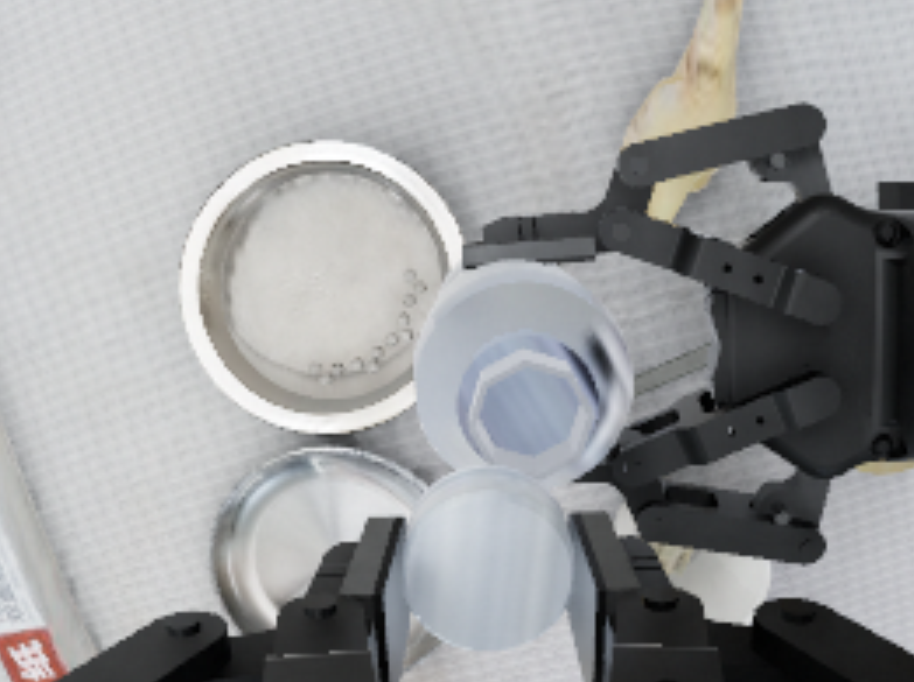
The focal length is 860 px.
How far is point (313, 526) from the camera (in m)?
0.46
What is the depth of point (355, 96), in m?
0.39
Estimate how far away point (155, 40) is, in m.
0.38
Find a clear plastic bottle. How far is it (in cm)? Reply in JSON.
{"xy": [495, 361], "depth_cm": 18.6}
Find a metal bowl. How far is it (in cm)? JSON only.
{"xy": [379, 166], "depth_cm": 36.9}
